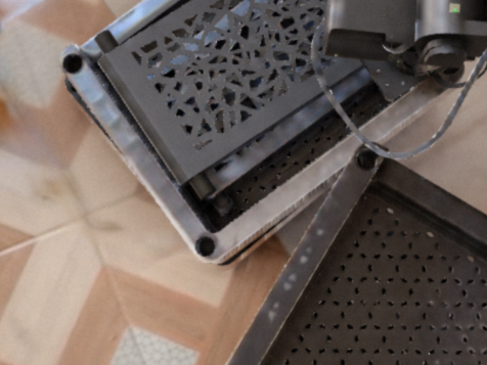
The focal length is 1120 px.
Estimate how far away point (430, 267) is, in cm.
114.2
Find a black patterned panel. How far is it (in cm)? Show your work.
Pixel: (234, 139)
Edges: (139, 125), (322, 3)
Apparent size = sqrt((322 - 139)^2 + (125 - 3)^2) = 220 px
Actual size: about 23.6 cm
Depth = focal length * actual size / apparent size = 1120 * 23.6 / 220 = 120.1 cm
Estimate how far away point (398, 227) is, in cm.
114.8
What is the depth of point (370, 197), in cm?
115.2
